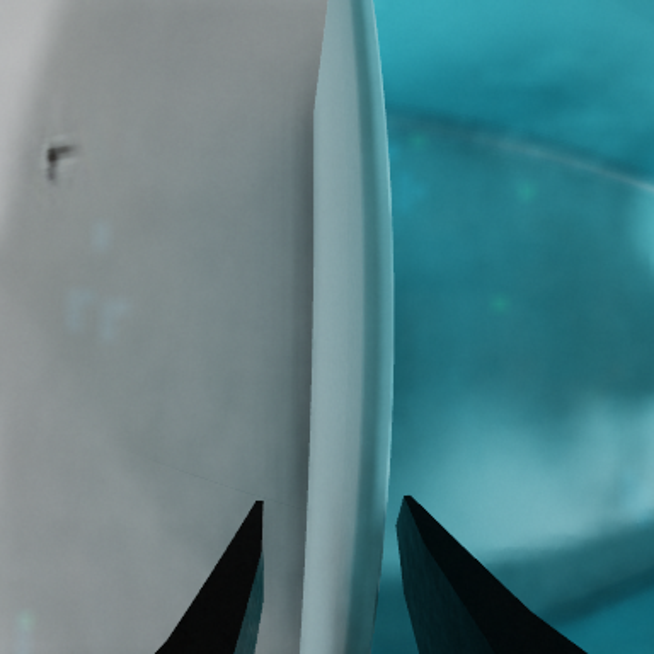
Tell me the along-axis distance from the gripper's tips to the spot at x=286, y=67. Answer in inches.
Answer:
5.4in
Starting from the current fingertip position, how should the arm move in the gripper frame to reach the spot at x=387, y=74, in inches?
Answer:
Right: 1.1in, then up: 3.8in, then forward: 4.0in
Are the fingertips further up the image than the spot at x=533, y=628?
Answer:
Yes
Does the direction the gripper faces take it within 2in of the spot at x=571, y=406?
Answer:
No
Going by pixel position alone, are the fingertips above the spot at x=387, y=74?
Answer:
No
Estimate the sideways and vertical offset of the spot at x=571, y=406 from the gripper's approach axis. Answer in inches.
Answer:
Right: 4.6in, then down: 1.0in
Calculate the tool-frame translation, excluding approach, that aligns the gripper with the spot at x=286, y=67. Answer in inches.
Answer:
Left: 0.3in, then up: 4.0in
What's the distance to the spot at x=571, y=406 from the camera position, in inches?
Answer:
6.4in
